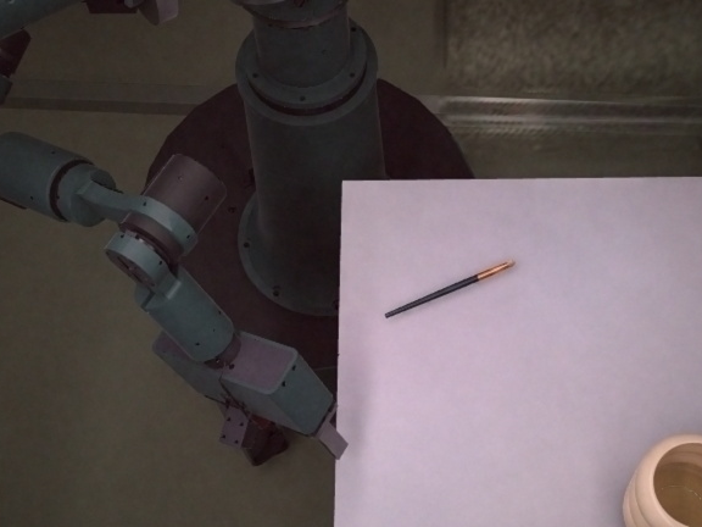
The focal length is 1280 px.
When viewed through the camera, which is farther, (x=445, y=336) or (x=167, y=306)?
(x=445, y=336)

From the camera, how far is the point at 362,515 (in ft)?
3.993

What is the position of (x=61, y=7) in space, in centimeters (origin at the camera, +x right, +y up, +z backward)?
(-19.9, 17.6, -88.2)

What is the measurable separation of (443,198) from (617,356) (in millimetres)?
251

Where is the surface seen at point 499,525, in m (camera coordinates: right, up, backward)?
(0.140, -0.247, -1.207)

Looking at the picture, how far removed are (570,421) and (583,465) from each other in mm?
45

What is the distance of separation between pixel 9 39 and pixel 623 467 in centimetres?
70.2

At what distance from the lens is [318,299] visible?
1.721 meters

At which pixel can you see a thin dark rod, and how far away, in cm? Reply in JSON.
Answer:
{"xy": [395, 311], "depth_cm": 130.5}

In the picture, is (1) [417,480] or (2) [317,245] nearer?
(1) [417,480]

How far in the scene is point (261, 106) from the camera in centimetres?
139.9

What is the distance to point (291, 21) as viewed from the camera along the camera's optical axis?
4.105ft

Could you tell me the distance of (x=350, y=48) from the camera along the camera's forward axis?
1393 mm

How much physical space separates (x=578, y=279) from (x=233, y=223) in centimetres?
63.2

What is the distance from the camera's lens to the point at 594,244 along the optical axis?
1336mm

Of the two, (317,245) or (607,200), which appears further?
(317,245)

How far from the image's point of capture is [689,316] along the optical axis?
1294 millimetres

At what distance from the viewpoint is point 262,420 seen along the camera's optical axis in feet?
4.043
